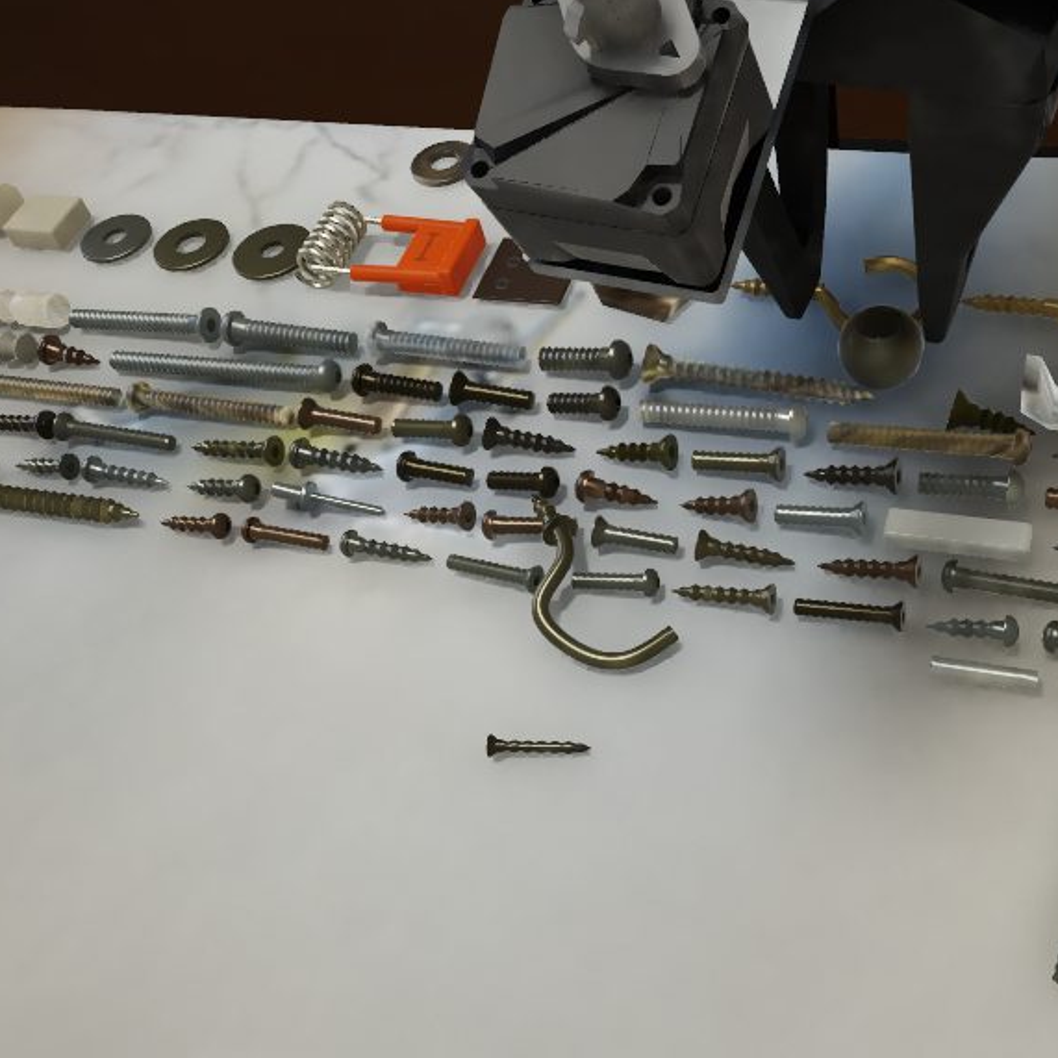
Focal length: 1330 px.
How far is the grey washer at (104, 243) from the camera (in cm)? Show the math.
Actual span ≈ 1.9 cm
Edge pixels: (81, 255), (148, 222)
Apparent span = √((148 − 81)² + (255 − 222)²) = 75 px
Distance from the camera = focal length × actual span ÷ apparent span = 1330 × 1.9 ÷ 75 = 33.7 cm
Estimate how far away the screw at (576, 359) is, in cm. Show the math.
Actual span ≈ 2.1 cm
Edge pixels: (537, 359), (633, 359)
Apparent span = 633 − 537 = 96 px
Distance from the camera = focal length × actual span ÷ apparent span = 1330 × 2.1 ÷ 96 = 29.1 cm
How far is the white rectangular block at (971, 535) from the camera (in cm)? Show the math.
Actual span ≈ 2.6 cm
Edge pixels: (885, 525), (1029, 542)
Apparent span = √((1029 − 885)² + (542 − 525)²) = 145 px
Distance from the camera = focal length × actual span ÷ apparent span = 1330 × 2.6 ÷ 145 = 23.8 cm
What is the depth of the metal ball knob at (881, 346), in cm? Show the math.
Actual span ≈ 1.7 cm
Edge pixels: (850, 377), (911, 317)
Apparent span = √((911 − 850)² + (377 − 317)²) = 86 px
Distance from the camera = focal length × actual span ÷ apparent span = 1330 × 1.7 ÷ 86 = 26.3 cm
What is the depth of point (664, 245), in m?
0.141
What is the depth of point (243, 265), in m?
0.334
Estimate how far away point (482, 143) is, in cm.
13.9
